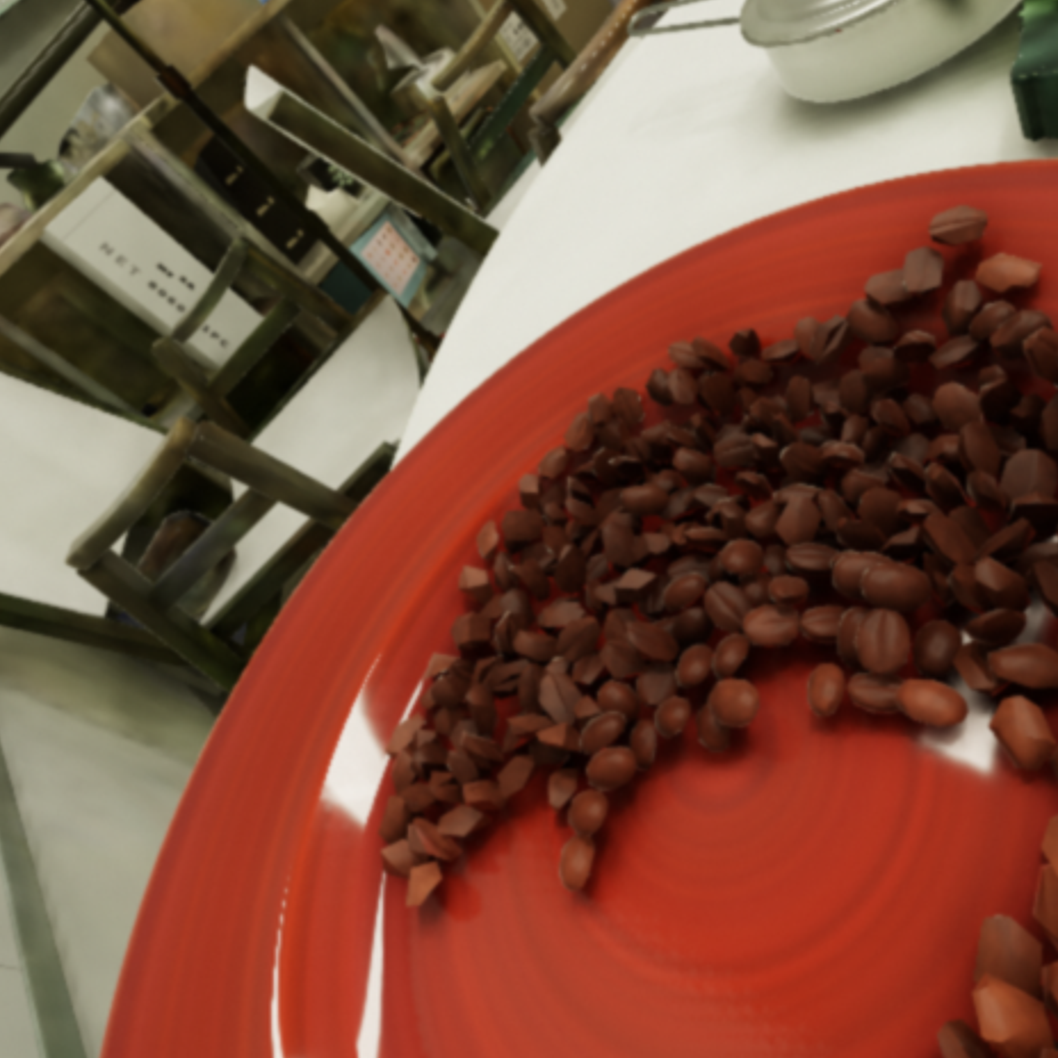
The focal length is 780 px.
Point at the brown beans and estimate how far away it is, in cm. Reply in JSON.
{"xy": [840, 625], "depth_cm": 13.6}
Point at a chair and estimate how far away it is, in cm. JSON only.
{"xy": [28, 534], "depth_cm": 102.7}
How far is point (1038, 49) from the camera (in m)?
0.19
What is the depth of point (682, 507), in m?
0.18
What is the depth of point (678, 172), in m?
0.30
